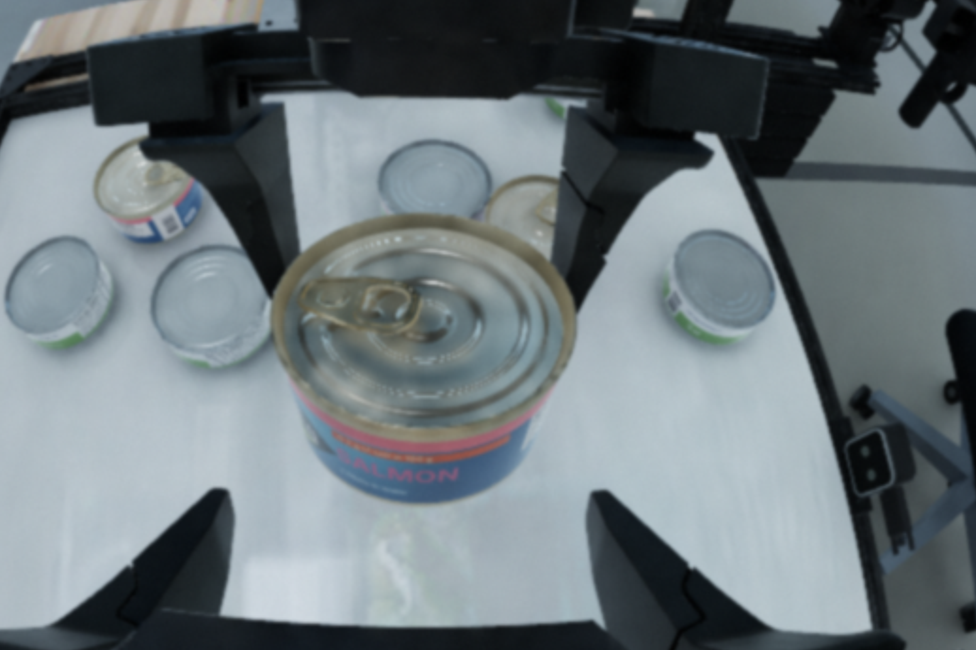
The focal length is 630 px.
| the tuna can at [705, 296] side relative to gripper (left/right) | right |
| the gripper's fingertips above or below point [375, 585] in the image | above |
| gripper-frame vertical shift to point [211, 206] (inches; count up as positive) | -1 |
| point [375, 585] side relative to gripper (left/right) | left |
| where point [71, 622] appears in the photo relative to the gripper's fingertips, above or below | below |
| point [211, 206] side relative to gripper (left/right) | left |
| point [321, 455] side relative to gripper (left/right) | left |
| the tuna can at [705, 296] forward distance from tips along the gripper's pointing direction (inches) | 11 |
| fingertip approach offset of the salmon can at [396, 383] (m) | 0.03 |
